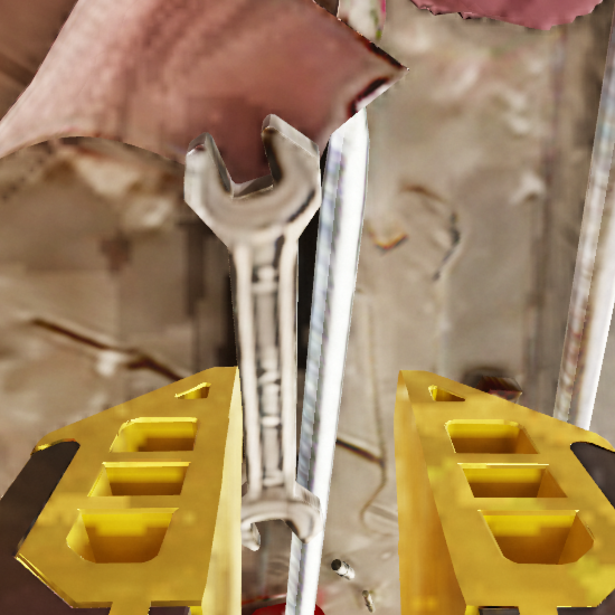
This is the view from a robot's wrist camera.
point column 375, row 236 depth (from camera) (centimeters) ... 15
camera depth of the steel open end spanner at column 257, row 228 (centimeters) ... 13
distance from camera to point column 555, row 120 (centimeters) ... 14
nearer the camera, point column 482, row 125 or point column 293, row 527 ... point column 482, row 125
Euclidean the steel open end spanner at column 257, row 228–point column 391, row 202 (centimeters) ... 3
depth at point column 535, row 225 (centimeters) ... 16
